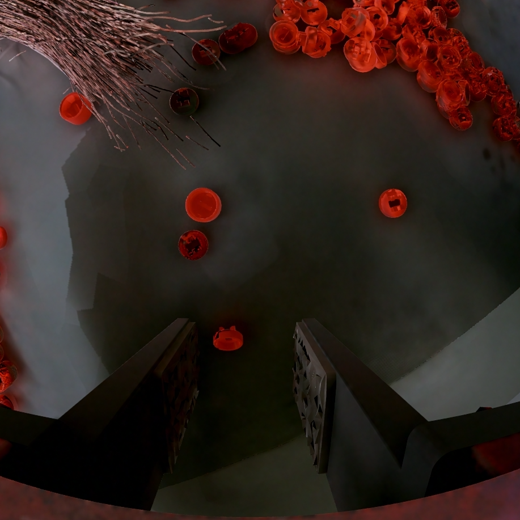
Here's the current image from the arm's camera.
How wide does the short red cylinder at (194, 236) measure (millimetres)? 14 mm
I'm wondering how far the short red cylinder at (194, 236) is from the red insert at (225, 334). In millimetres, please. 45 mm
